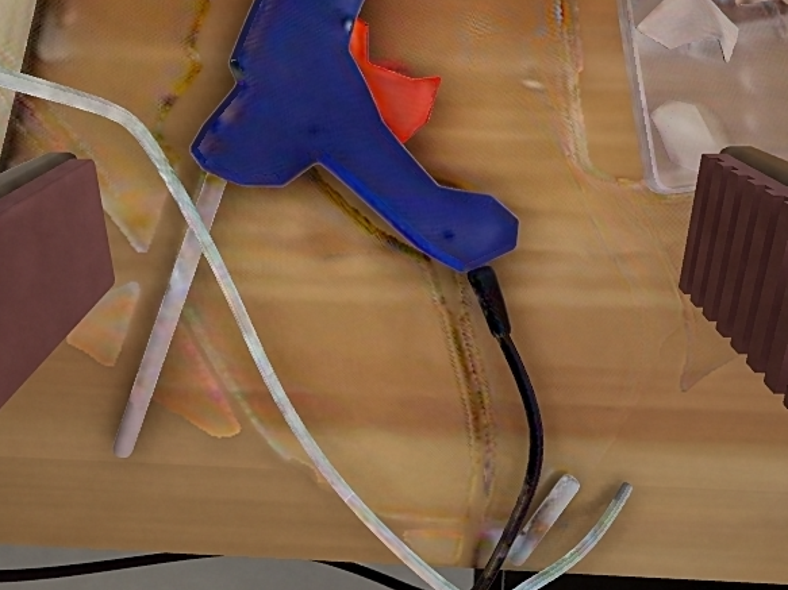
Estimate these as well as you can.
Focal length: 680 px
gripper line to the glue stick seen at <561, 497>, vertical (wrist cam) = down by 13.8 centimeters
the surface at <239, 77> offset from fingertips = left by 4.9 centimeters, then up by 0.2 centimeters, then forward by 11.5 centimeters
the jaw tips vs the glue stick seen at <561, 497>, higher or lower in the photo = higher
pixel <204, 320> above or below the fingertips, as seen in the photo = below
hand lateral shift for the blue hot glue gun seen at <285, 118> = left by 3.4 centimeters
